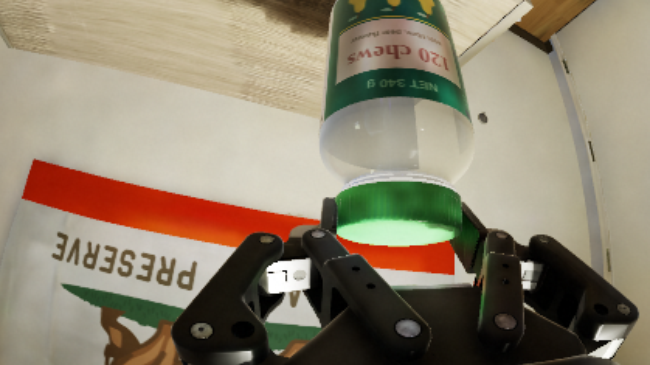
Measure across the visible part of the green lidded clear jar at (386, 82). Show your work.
Physical span ≈ 7.4 cm
Endpoints: (324, 83), (463, 81)
Apparent span = √((463 - 324)² + (83 - 81)²) = 139 px
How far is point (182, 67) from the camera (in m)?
0.367
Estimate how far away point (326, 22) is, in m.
0.290
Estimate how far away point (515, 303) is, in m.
0.071
